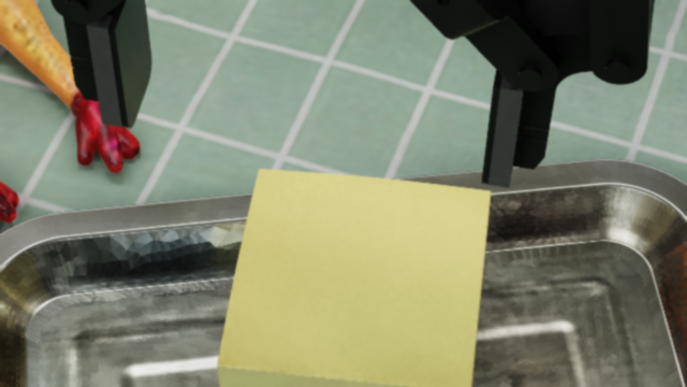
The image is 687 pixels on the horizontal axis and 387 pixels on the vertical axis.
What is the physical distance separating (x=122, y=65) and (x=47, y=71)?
224 millimetres

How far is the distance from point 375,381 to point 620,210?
14.8cm

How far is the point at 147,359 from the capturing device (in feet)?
1.784

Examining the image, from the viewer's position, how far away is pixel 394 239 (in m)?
0.487

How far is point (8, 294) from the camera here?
55.0cm

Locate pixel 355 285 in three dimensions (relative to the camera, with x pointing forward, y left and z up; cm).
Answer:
(47.7, -0.4, -2.6)

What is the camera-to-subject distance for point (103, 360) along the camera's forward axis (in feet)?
1.784

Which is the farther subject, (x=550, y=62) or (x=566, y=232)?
(x=566, y=232)

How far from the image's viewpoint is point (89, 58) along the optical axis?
0.393 meters

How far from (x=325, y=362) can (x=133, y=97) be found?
101 mm

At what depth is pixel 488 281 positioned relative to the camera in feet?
1.845

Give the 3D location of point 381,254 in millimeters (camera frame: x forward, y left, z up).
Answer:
(484, -11, -17)

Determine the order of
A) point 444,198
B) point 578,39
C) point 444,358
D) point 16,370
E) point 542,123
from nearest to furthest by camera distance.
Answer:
point 578,39 < point 542,123 < point 444,358 < point 444,198 < point 16,370

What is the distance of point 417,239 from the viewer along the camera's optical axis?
487 millimetres

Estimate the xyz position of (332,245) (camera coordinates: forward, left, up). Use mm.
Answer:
(486, 3, -15)

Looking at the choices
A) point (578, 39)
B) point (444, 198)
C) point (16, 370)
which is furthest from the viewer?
point (16, 370)

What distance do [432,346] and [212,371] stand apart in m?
0.103

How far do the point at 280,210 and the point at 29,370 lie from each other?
109 mm

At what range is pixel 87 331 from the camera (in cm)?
55.1

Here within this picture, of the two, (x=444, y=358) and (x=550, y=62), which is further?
(x=444, y=358)

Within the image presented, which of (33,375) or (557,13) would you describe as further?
(33,375)

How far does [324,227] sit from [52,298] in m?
0.117

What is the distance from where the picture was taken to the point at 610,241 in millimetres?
572
